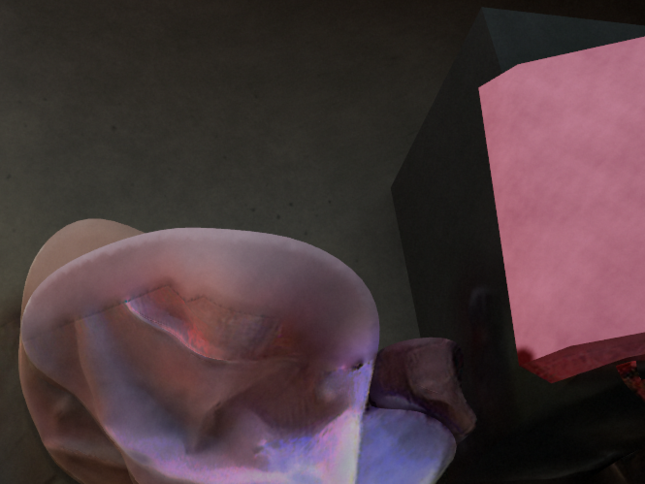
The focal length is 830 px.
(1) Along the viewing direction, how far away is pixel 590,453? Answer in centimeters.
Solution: around 105.8 centimetres
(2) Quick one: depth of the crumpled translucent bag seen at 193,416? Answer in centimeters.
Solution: around 80.5 centimetres
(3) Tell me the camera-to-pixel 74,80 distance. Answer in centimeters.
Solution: around 132.8 centimetres
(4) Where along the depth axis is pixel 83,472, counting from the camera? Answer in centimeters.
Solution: around 91.5 centimetres
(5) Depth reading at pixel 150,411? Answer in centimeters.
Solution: around 80.6 centimetres
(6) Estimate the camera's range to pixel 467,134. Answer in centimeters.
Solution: around 108.3 centimetres
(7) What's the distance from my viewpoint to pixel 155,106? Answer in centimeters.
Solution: around 133.8 centimetres
